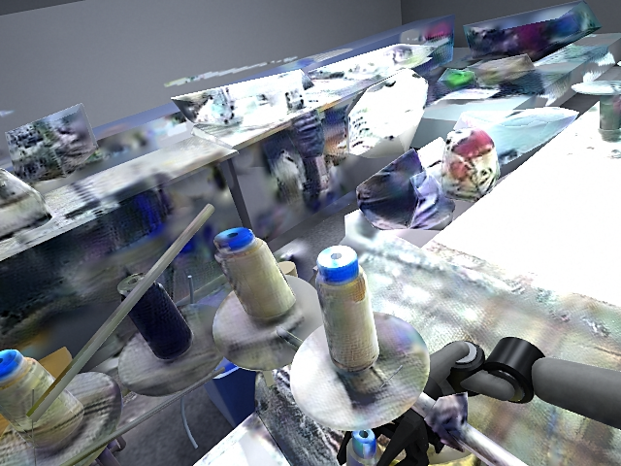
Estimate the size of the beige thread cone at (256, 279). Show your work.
Real span: about 11.4 cm
Opposite edges: (228, 230), (277, 315)
Span in the image = sqrt((277 - 228)^2 + (315 - 230)^2) = 98 px
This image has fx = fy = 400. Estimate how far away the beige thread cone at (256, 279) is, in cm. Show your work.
Depth = focal length * real span / span in the image = 400 * 11.4 / 98 = 46.5 cm
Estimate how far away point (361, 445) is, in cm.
44.5
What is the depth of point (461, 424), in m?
0.345
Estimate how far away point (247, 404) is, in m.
1.409
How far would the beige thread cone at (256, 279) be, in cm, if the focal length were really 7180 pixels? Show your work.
Depth = focal length * real span / span in the image = 7180 * 11.4 / 98 = 835.2 cm
